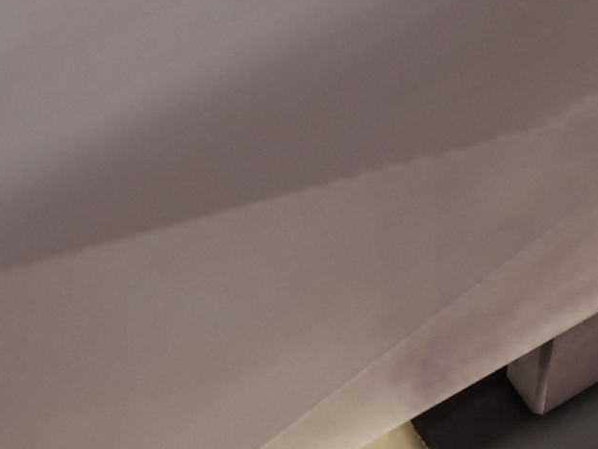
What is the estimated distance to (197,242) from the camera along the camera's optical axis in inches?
16.34

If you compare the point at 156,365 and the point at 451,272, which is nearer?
the point at 156,365

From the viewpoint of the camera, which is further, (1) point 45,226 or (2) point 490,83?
(2) point 490,83

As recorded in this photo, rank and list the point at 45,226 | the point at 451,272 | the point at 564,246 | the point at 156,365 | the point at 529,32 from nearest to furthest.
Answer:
the point at 45,226 → the point at 529,32 → the point at 156,365 → the point at 451,272 → the point at 564,246

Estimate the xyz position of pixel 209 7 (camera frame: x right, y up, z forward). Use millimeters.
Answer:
(-20, 48, 334)

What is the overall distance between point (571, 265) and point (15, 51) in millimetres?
336

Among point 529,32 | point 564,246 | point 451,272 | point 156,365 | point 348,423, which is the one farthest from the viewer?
point 348,423

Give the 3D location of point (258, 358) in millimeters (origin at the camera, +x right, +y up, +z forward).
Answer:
(-14, -45, 510)

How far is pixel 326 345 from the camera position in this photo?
0.53m

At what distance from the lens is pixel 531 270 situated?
583mm

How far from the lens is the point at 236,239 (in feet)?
1.40

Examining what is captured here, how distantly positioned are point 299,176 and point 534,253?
0.18m

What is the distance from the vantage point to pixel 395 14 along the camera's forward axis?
0.37m

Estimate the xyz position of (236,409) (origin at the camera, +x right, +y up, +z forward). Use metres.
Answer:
(-0.022, -0.065, 0.539)

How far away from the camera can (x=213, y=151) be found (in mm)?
378

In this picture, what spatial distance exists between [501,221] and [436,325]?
0.231 ft

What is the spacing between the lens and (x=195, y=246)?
0.42 metres

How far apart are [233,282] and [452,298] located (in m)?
0.14

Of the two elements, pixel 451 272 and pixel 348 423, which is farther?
pixel 348 423

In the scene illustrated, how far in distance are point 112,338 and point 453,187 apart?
118mm

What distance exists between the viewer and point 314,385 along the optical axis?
56.2 cm

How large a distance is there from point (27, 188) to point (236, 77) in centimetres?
5.5

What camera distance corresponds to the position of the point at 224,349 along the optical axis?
488 mm
